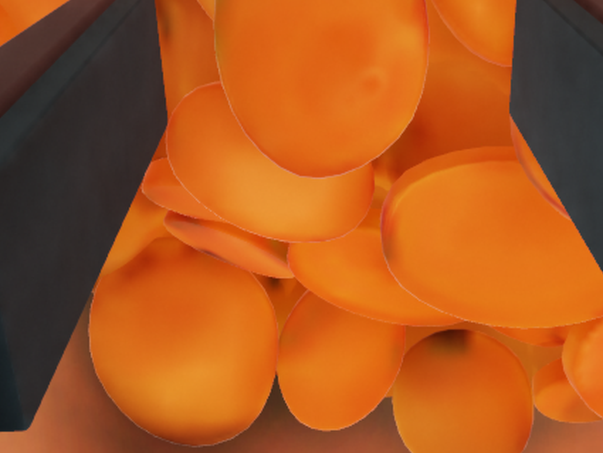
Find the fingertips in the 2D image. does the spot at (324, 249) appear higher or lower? Lower.
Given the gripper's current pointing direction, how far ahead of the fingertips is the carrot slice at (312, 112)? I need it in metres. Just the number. 0.011
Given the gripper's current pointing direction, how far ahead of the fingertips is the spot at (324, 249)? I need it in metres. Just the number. 0.026
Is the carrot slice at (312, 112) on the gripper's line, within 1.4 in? Yes.
